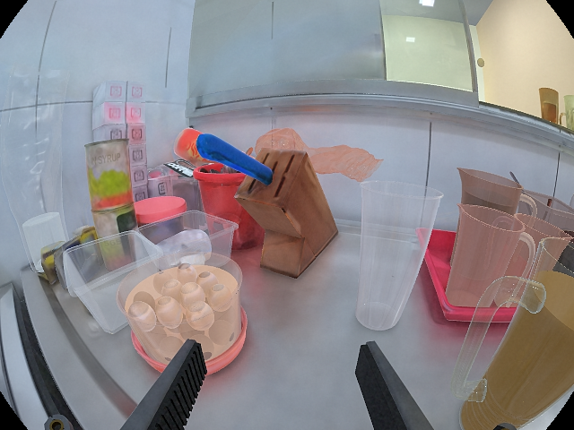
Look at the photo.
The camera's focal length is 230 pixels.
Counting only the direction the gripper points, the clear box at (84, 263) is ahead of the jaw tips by 147 millimeters.
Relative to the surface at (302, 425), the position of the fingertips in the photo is higher.
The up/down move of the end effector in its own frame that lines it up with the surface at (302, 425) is 100 millimeters down.
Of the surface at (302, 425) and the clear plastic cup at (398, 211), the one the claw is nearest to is the surface at (302, 425).
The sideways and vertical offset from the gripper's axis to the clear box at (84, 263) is 308 millimeters left and 26 millimeters down.
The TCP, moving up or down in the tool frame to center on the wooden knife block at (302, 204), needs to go 55 millimeters up.
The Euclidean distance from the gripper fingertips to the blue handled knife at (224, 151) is 181 millimeters.
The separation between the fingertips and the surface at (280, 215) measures 197 millimeters.
